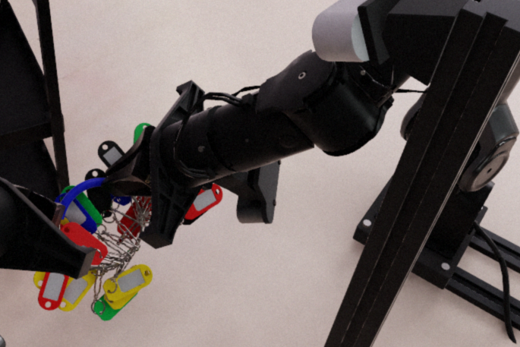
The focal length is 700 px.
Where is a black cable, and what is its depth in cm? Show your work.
Position in the image: (505, 294)
Opposite edges: (501, 256), (511, 340)
Apparent size = sqrt((511 - 501)^2 + (340 - 256)^2) = 85 px
Physical size: about 8.7 cm
Depth = focal length * physical size / apparent size = 700 * 8.7 / 85 = 71.6 cm
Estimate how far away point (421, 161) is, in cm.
37.8
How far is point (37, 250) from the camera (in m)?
0.493
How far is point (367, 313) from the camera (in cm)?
48.6
